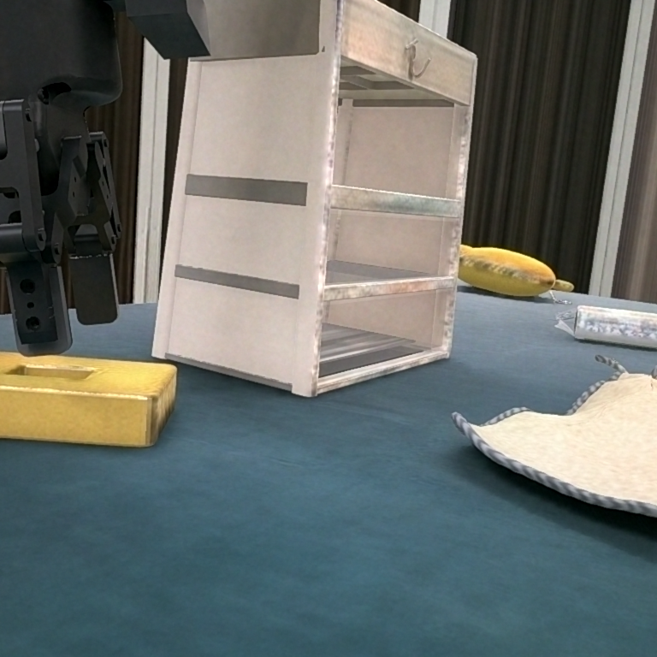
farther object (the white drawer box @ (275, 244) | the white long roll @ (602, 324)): The white long roll
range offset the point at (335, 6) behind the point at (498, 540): 0.145 meters
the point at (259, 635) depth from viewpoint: 0.211 meters
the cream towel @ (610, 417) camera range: 0.396 meters
